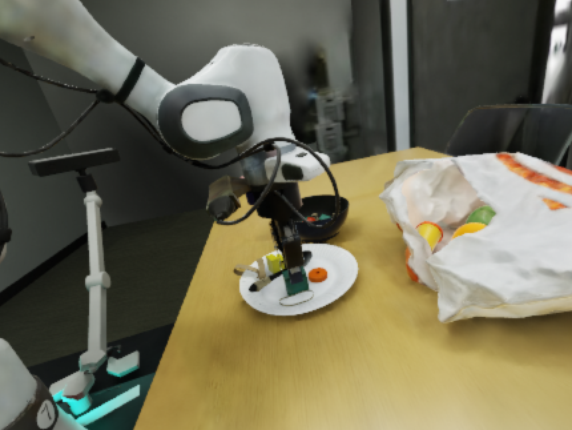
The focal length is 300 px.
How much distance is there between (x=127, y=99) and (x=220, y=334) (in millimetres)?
372

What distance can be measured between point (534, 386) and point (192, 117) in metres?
0.473

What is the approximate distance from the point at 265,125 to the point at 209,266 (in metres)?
0.406

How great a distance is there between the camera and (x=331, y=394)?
13.32 inches

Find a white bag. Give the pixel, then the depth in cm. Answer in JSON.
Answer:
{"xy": [542, 246], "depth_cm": 34.4}

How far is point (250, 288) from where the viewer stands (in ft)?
1.747

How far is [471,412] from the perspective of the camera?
288mm

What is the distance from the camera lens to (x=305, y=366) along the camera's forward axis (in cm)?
38.2

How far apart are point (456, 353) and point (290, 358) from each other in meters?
0.210

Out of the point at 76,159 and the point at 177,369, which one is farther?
the point at 76,159

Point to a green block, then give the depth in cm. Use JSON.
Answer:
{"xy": [295, 289], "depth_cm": 52.0}

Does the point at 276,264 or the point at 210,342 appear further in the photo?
the point at 276,264

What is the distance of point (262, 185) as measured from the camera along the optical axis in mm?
431

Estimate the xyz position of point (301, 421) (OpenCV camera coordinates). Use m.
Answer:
(0.017, 0.225, 0.317)

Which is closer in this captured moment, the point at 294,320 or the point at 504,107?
the point at 294,320

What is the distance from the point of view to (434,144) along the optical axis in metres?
1.974

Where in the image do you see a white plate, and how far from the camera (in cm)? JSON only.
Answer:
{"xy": [343, 266], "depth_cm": 55.8}

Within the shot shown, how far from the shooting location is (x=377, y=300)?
0.471m

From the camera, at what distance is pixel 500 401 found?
11.47 inches

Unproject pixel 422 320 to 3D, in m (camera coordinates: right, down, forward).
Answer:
(0.195, 0.151, 0.413)
